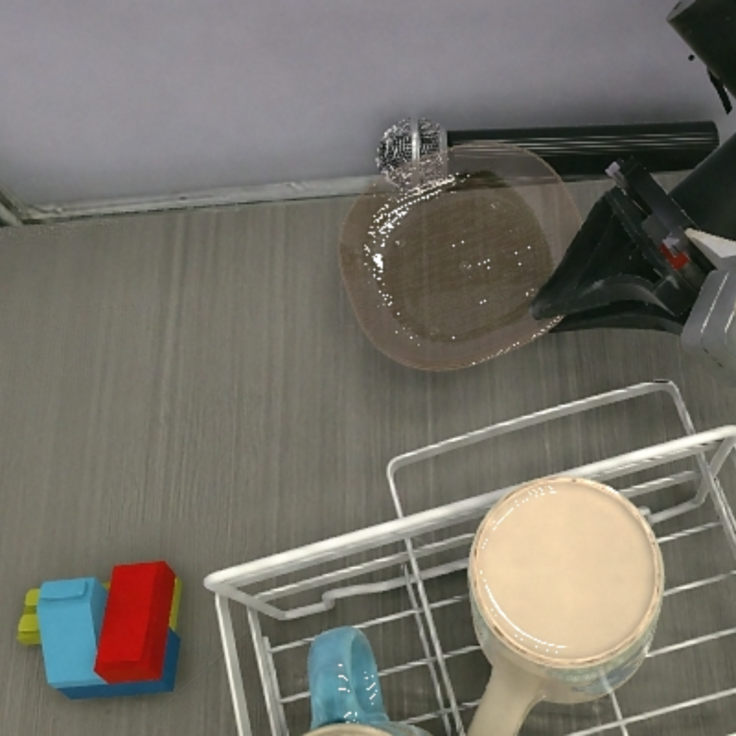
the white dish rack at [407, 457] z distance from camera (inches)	19.9
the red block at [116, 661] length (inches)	2.6
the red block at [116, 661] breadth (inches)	1.5
